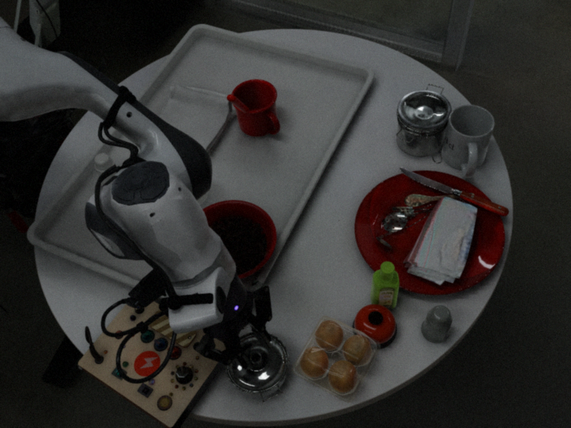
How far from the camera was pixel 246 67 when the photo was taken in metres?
1.362

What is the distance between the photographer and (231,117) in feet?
4.164

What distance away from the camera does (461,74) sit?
2337mm

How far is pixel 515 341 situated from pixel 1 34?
4.990 feet

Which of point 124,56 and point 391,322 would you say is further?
point 124,56

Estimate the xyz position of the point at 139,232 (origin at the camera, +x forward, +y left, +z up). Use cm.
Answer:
(68.9, 16.5, -2.0)

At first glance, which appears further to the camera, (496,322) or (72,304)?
(496,322)

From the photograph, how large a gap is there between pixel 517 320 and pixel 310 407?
1043 millimetres

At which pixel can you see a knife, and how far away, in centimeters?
[478, 201], 108.3 centimeters

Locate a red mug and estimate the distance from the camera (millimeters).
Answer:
(262, 101), 1266 millimeters

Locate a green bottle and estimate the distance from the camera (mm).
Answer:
(382, 284), 944 mm

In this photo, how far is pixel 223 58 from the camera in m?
1.386

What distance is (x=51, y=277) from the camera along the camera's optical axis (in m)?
1.097

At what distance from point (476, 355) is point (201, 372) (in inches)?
40.41

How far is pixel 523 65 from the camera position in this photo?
7.683ft

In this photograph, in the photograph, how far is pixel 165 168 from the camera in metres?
0.698

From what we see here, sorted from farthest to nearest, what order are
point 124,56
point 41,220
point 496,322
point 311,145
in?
point 124,56
point 496,322
point 311,145
point 41,220

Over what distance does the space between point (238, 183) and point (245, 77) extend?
291 millimetres

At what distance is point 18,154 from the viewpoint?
1.260 metres

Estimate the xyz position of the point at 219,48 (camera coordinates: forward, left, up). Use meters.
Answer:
(1.406, 0.152, 0.382)
